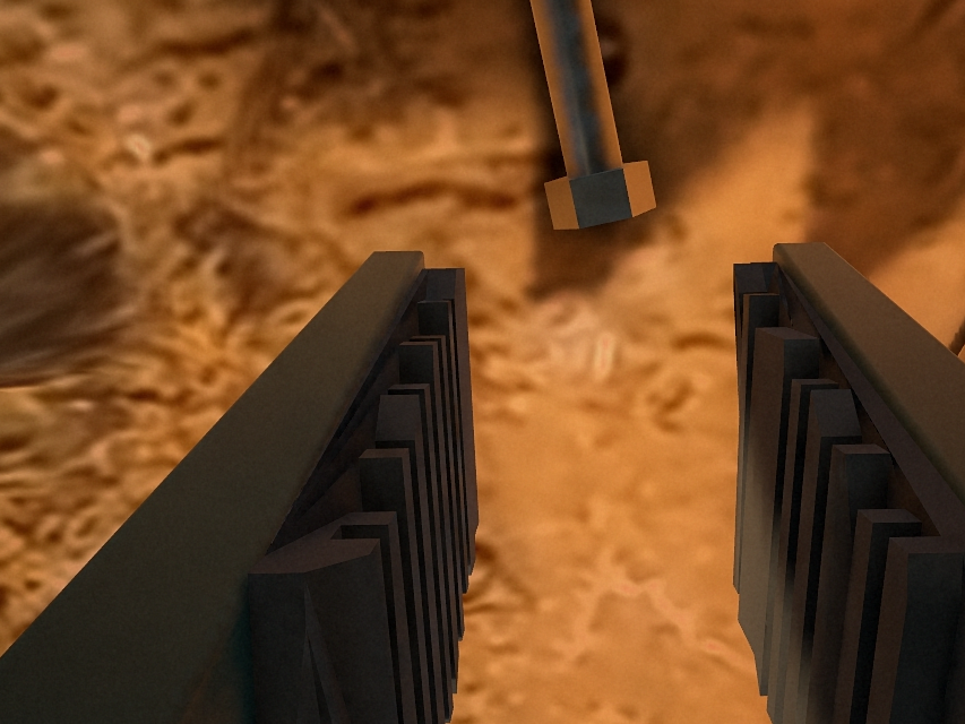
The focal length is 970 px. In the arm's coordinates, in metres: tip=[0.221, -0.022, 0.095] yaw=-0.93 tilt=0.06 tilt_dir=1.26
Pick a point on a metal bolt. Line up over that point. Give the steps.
Metal bolt: at (560, 22)
Spot straight below the gripper: (601, 289)
Error right in the picture: about -0.003 m
Error up in the picture: about 0.029 m
Picture right, in the arm's axes = (cos(yaw), sin(yaw)) = (cos(-0.93), sin(-0.93)) = (0.598, -0.802)
Picture up, in the arm's axes = (-sin(yaw), cos(yaw)) = (0.802, 0.598)
Move = error right * picture right + error up * picture up = -0.003 * (0.598, -0.802) + 0.029 * (0.802, 0.598) = (0.021, 0.020) m
Goal = tip + move = (0.221, -0.022) + (0.021, 0.020) = (0.242, -0.002) m
Length of the move = sqrt(0.021^2 + 0.020^2) = 0.029 m
Lined up to begin with (within 0.02 m)? 0.029 >= 0.02, so no
